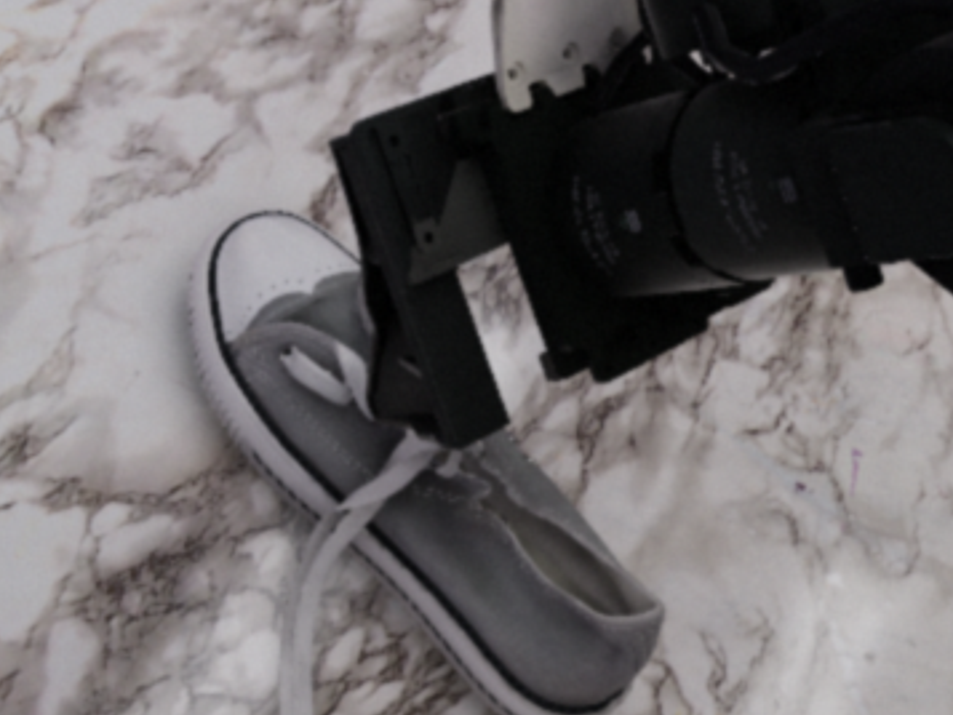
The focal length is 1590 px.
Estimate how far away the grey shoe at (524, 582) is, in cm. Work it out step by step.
Physical size ~ 7.7 cm
Opposite edges: (444, 656), (589, 523)
Size in pixels = sqrt((589 - 444)**2 + (656 - 523)**2) = 197 px
Depth = focal length * physical size / size in pixels = 1590 * 7.7 / 197 = 62.1 cm
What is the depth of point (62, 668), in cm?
58.2
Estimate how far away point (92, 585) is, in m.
0.603
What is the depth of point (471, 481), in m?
0.609
